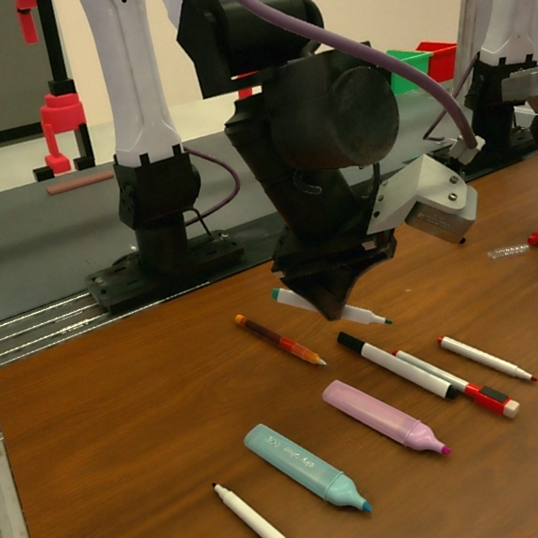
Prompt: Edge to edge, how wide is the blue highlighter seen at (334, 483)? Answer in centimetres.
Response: 2.3

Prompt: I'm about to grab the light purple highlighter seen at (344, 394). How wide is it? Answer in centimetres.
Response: 2.2

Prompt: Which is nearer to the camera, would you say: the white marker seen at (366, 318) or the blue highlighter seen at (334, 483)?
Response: blue highlighter

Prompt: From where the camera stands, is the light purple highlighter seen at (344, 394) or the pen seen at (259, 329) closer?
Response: light purple highlighter

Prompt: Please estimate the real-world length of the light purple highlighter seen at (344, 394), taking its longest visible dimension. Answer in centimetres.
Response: 10.6

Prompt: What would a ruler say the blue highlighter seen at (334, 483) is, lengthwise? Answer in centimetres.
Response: 10.7

